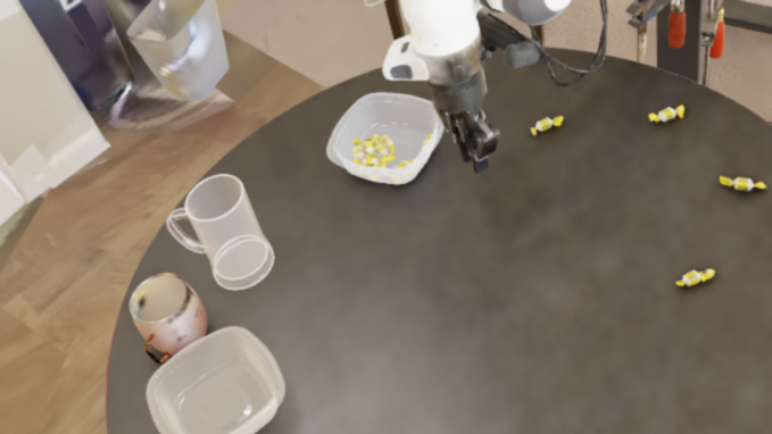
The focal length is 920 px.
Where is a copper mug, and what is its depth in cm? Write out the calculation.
Pixel: (169, 309)
Endpoints: (139, 331), (196, 294)
Apparent size = sqrt((196 - 139)^2 + (331 - 294)^2) = 68 px
True size: about 9.4 cm
Distance = focal length * true size / apparent size = 920 * 9.4 / 68 = 127.2 cm
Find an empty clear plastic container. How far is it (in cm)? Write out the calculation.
Pixel: (241, 390)
Endpoints: (159, 431), (272, 355)
Apparent size = sqrt((272 - 159)^2 + (431 - 355)^2) = 136 px
True size: about 17.8 cm
Distance = focal length * true size / apparent size = 920 * 17.8 / 136 = 120.4 cm
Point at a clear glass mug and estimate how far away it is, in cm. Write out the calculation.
Pixel: (225, 224)
Endpoints: (191, 192), (268, 272)
Apparent size = sqrt((268 - 191)^2 + (272 - 192)^2) = 111 px
True size: about 17.1 cm
Distance = focal length * true size / apparent size = 920 * 17.1 / 111 = 141.7 cm
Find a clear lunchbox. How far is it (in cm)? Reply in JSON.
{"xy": [414, 122], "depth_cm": 152.1}
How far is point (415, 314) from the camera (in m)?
1.30
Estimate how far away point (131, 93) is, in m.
3.03
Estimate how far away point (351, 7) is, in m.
3.03
